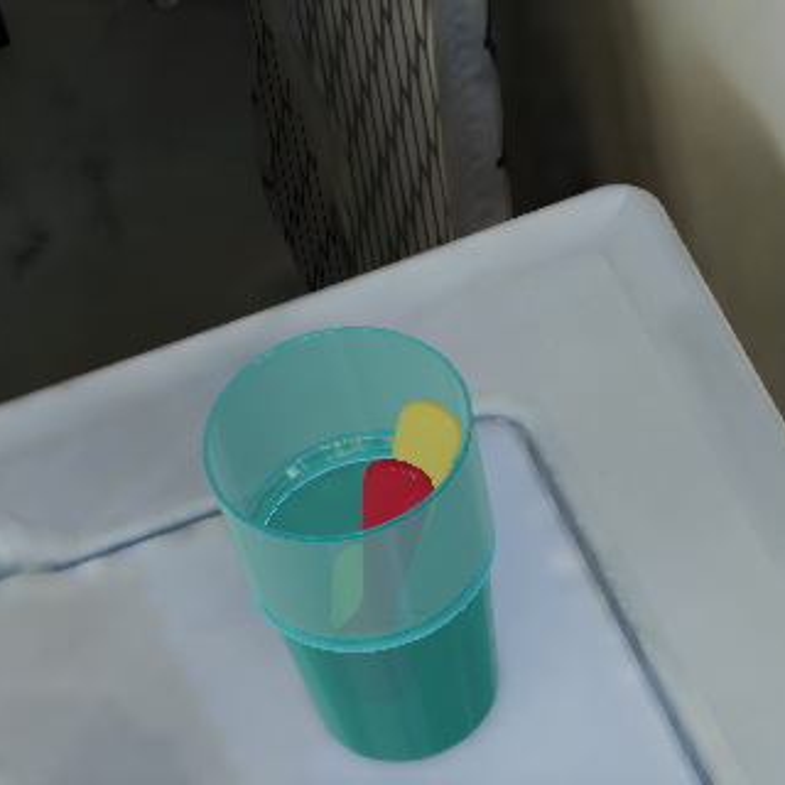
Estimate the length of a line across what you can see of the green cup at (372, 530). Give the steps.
Actual size: about 15.3 cm
Edges: (302, 336), (451, 748)
Size in pixels = sqrt((451 - 302)^2 + (748 - 336)^2) = 438 px
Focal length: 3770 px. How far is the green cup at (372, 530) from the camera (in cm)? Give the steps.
Depth = focal length * actual size / size in pixels = 3770 * 15.3 / 438 = 131.7 cm
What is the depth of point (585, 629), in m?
1.298
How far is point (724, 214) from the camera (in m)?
1.605
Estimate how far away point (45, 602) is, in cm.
133.9
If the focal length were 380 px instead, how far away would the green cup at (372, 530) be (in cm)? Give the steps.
Depth = focal length * actual size / size in pixels = 380 * 15.3 / 438 = 13.3 cm
